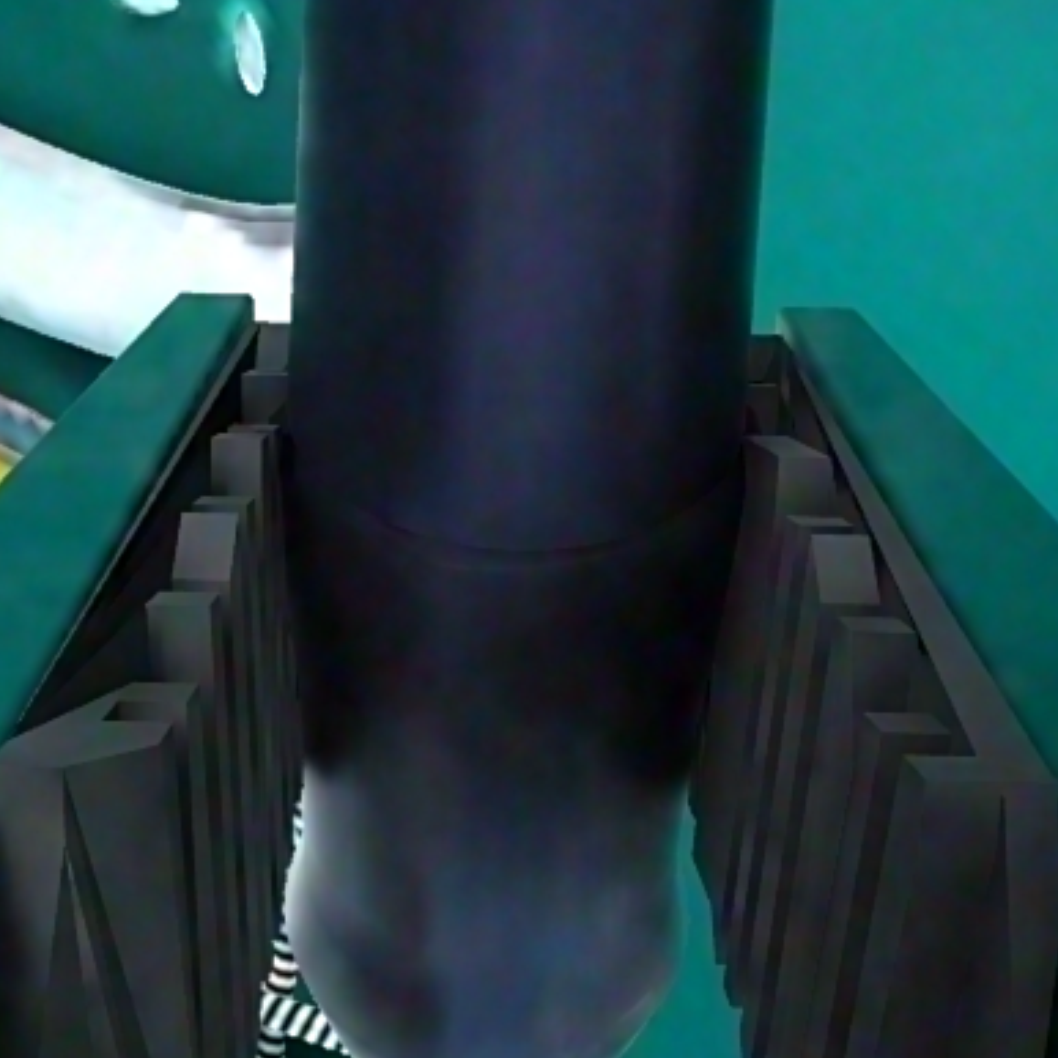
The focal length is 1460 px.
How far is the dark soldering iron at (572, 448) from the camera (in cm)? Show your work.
True size ≈ 2.0 cm
Endpoints: (282, 437), (745, 456)
Apparent size = √((745 − 282)² + (456 − 437)²) = 463 px
Depth = focal length × true size ÷ apparent size = 1460 × 2.0 ÷ 463 = 6.3 cm
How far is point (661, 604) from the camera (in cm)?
6.1
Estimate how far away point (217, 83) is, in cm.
17.9
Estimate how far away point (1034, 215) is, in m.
0.177
